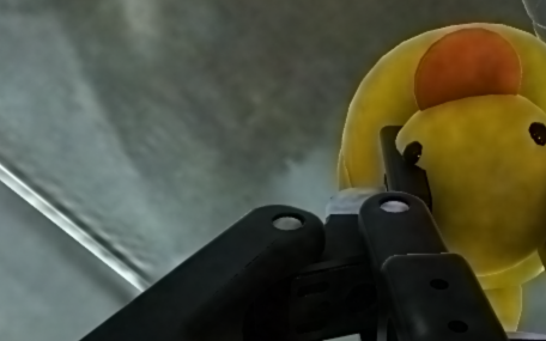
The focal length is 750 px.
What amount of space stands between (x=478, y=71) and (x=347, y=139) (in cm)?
4.6

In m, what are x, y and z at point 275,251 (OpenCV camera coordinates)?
(0.001, 0.012, 0.113)

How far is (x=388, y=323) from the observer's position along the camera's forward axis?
0.331 ft

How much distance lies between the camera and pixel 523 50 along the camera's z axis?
0.543 ft

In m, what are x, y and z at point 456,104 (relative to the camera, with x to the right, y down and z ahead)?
(0.036, -0.013, 0.146)

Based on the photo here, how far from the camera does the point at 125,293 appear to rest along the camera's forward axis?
0.416 metres

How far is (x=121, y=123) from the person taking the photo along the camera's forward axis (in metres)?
0.377

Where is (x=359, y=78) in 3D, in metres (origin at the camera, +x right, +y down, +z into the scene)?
(0.041, -0.043, 0.349)

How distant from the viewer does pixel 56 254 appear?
0.394 metres

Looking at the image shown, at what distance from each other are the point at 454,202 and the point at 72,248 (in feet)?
0.992

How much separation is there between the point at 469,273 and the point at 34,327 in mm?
300

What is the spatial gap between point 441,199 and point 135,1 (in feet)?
0.774

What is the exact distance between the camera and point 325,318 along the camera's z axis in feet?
0.401

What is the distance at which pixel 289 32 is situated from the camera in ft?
1.120

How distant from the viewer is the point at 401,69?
0.171 meters

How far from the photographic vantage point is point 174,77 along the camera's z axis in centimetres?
36.0
